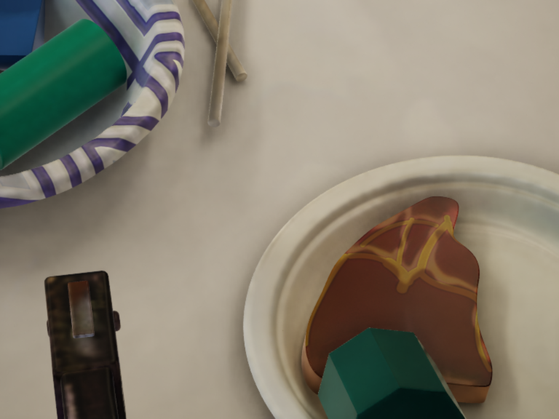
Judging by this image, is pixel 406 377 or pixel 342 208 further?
pixel 342 208

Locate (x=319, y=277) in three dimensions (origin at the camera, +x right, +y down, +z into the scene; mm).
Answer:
(14, 24, 794)

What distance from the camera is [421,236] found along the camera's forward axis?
79.1 centimetres

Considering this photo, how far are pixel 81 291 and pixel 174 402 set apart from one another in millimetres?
217

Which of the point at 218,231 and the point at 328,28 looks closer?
the point at 218,231

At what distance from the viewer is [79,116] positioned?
851 mm

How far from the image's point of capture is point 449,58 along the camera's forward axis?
0.87 m

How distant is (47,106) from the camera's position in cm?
82.3

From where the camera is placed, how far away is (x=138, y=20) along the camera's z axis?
84.7 centimetres

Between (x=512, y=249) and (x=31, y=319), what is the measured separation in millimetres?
172

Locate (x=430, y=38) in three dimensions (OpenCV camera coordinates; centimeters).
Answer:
(5.8, -6.6, 87.7)

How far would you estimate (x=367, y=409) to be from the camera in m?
0.70

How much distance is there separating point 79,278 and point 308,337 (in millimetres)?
209

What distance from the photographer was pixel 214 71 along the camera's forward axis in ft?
2.81

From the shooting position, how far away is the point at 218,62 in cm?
85.8

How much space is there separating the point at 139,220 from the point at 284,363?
0.299ft

